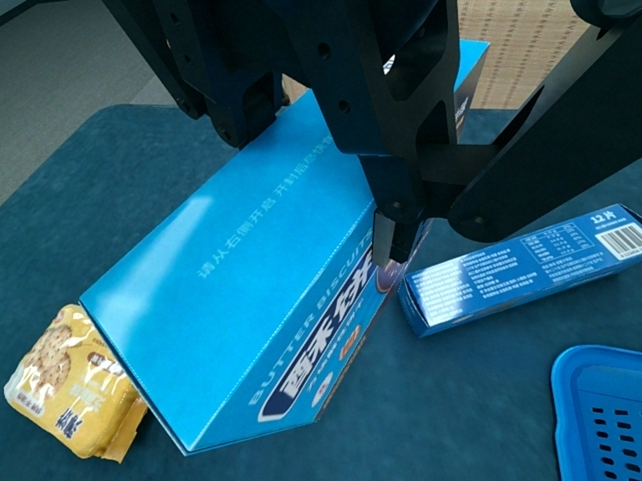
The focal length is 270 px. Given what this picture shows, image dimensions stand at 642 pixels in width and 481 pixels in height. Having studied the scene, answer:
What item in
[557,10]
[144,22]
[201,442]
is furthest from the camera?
[557,10]

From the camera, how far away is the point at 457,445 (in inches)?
8.36

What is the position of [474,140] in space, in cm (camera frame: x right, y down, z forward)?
(21.2, -13.8, 37.3)

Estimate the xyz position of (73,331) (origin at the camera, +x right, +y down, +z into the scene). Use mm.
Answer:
(-228, 85, 250)

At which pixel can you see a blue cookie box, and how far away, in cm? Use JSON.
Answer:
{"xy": [271, 348], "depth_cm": 6.0}

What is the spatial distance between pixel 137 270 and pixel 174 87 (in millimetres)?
63

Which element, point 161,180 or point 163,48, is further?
point 161,180

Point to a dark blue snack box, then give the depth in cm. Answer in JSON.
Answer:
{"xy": [460, 290], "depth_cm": 22.4}

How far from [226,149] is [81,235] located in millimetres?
242

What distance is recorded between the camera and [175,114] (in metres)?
0.51

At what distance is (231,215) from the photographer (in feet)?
0.27

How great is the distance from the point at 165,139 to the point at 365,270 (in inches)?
19.99

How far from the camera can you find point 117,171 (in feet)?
1.48

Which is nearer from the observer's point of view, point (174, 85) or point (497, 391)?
point (174, 85)

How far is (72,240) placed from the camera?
1.261ft

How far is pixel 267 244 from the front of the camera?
7.2 centimetres

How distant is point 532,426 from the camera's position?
0.695ft

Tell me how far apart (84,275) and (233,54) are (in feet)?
1.35

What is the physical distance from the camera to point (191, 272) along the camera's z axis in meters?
0.07
